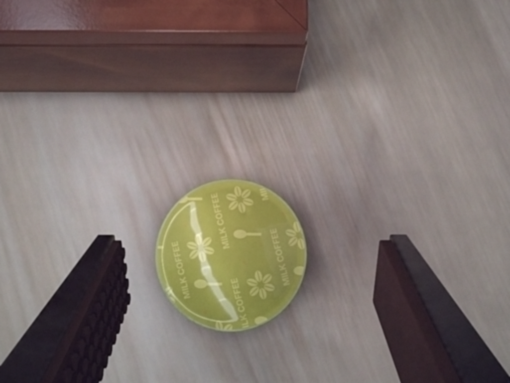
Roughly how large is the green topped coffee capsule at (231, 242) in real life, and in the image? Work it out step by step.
Physical size ≈ 5.4 cm
Edges: (231, 179), (231, 331)
Apparent size = 331 − 179 = 152 px
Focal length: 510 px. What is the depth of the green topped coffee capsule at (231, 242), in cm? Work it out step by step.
Depth = focal length × physical size ÷ apparent size = 510 × 5.4 ÷ 152 = 18.1 cm
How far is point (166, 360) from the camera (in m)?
0.21
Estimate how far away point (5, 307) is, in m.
0.21
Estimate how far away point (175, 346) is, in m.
0.21
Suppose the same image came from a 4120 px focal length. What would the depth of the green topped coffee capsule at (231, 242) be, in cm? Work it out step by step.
Depth = focal length × physical size ÷ apparent size = 4120 × 5.4 ÷ 152 = 146.4 cm
